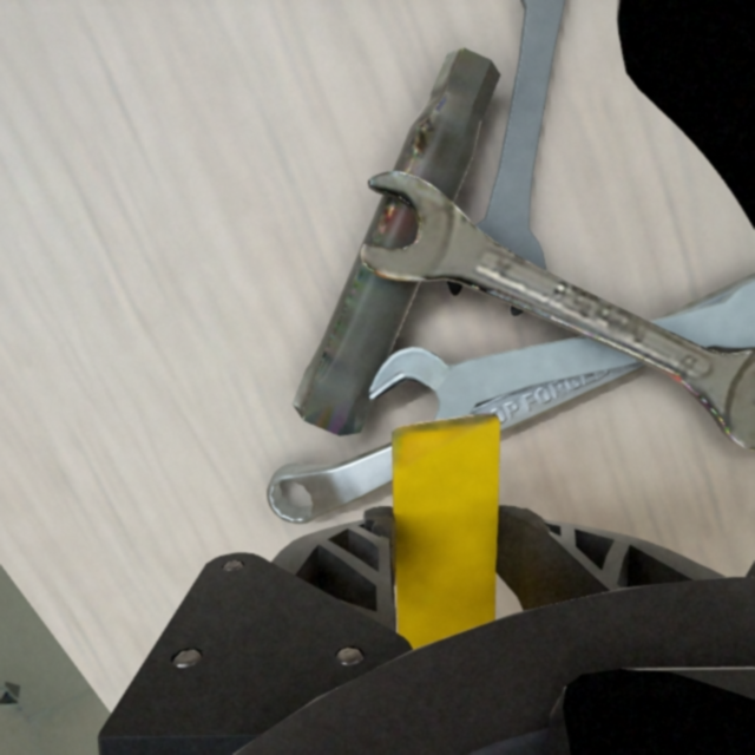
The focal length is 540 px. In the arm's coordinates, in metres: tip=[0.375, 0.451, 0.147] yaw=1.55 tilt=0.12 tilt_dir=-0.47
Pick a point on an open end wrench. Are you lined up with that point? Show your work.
Open end wrench: pixel (512, 367)
Going straight down, the gripper lands at: (432, 459)
Gap right in the picture ≈ 0.024 m
Gap up in the picture ≈ 0.032 m
Picture right, in the arm's axes = (cos(yaw), sin(yaw)) = (cos(1.55), sin(1.55)) = (0.021, 1.000)
Picture up, in the arm's axes = (-sin(yaw), cos(yaw)) = (-1.000, 0.021)
Move = gap right * picture right + gap up * picture up = 0.024 * (0.021, 1.000) + 0.032 * (-1.000, 0.021) = (-0.031, 0.025) m
Goal = tip + move = (0.375, 0.451) + (-0.031, 0.025) = (0.344, 0.476) m
Length of the move = sqrt((-0.031)^2 + 0.025^2) = 0.040 m
Lined up (within 0.02 m)? 0.040 >= 0.02, so no
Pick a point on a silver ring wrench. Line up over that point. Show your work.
Silver ring wrench: pixel (337, 485)
Going straight down, the gripper lands at: (432, 459)
Gap right in the picture ≈ -0.032 m
Gap up in the picture ≈ -0.010 m
Picture right, in the arm's axes = (cos(yaw), sin(yaw)) = (cos(1.55), sin(1.55)) = (0.021, 1.000)
Picture up, in the arm's axes = (-sin(yaw), cos(yaw)) = (-1.000, 0.021)
Move = gap right * picture right + gap up * picture up = -0.032 * (0.021, 1.000) + (-0.010) * (-1.000, 0.021) = (0.009, -0.032) m
Goal = tip + move = (0.375, 0.451) + (0.009, -0.032) = (0.384, 0.419) m
Length of the move = sqrt(0.009^2 + (-0.032)^2) = 0.033 m
Lined up to begin with (within 0.02 m)? 0.033 >= 0.02, so no
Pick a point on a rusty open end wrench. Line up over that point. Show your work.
Rusty open end wrench: pixel (498, 270)
Going straight down, the gripper lands at: (432, 459)
Gap right in the picture ≈ 0.017 m
Gap up in the picture ≈ 0.062 m
Picture right, in the arm's axes = (cos(yaw), sin(yaw)) = (cos(1.55), sin(1.55)) = (0.021, 1.000)
Picture up, in the arm's axes = (-sin(yaw), cos(yaw)) = (-1.000, 0.021)
Move = gap right * picture right + gap up * picture up = 0.017 * (0.021, 1.000) + 0.062 * (-1.000, 0.021) = (-0.062, 0.018) m
Goal = tip + move = (0.375, 0.451) + (-0.062, 0.018) = (0.313, 0.469) m
Length of the move = sqrt((-0.062)^2 + 0.018^2) = 0.065 m
Lined up to begin with (within 0.02 m)? 0.065 >= 0.02, so no
